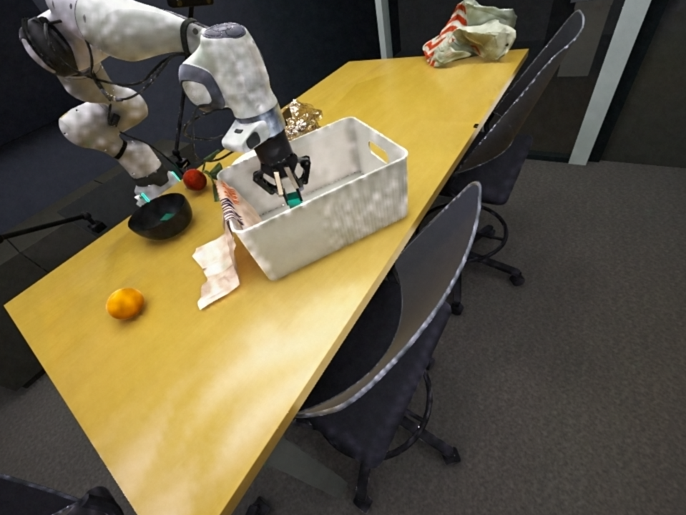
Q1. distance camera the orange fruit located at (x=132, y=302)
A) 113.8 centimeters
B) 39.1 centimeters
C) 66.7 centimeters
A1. C)

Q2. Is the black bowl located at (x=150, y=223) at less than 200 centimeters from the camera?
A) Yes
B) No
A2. A)

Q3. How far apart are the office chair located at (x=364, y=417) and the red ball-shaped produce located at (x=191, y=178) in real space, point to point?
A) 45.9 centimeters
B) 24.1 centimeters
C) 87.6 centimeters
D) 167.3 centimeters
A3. C)

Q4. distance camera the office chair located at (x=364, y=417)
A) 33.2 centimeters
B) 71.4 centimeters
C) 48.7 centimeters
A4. B)

